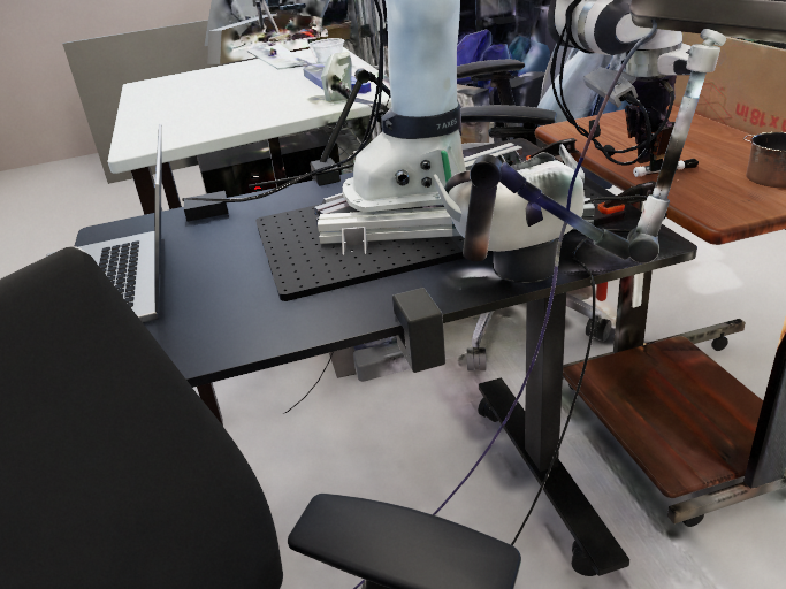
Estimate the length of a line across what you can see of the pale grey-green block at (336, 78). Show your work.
Actual size ≈ 11.7 cm
Edges: (336, 52), (336, 100)
Size in pixels = 100 - 52 = 48 px
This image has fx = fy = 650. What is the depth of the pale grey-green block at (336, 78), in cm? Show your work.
Distance from the camera = focal length × actual size / size in pixels = 650 × 11.7 / 48 = 158.4 cm
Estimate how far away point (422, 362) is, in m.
0.906
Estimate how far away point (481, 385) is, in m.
1.826
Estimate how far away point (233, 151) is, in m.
2.624
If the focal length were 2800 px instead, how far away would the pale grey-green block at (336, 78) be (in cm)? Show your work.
Distance from the camera = focal length × actual size / size in pixels = 2800 × 11.7 / 48 = 682.5 cm
